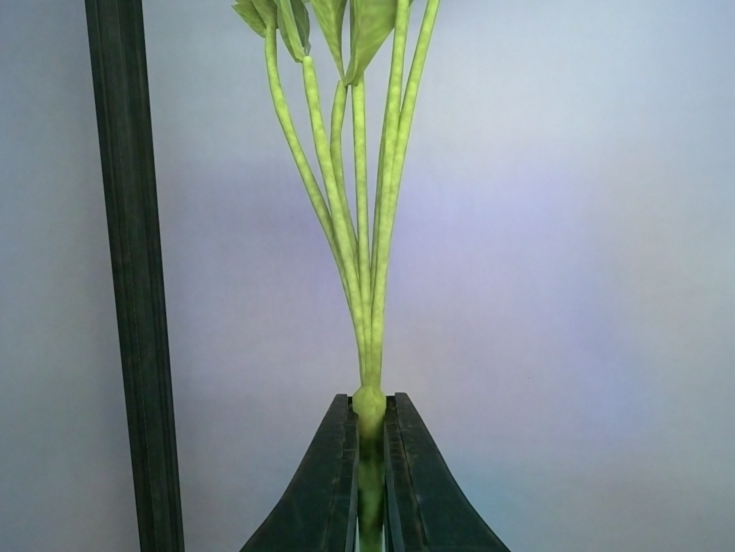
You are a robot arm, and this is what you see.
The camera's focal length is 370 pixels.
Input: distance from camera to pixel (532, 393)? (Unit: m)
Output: 0.338 metres
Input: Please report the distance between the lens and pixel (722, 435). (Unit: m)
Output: 0.326 metres
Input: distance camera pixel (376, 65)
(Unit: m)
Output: 0.307 metres
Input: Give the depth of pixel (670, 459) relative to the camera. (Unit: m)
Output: 0.334 metres
